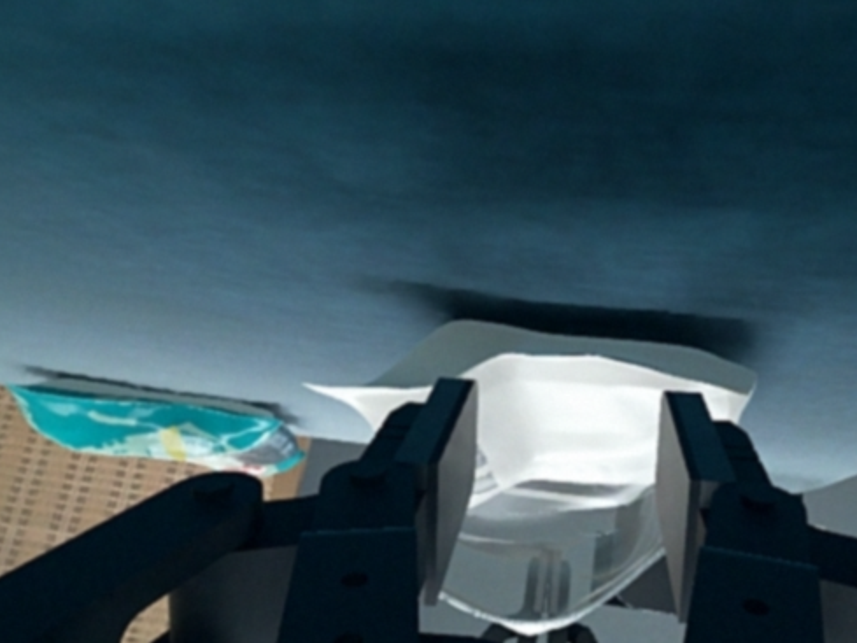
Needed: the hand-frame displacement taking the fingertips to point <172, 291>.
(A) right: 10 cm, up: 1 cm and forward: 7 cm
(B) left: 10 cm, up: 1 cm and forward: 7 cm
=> (B)
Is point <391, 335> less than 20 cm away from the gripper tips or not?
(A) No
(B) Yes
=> (B)
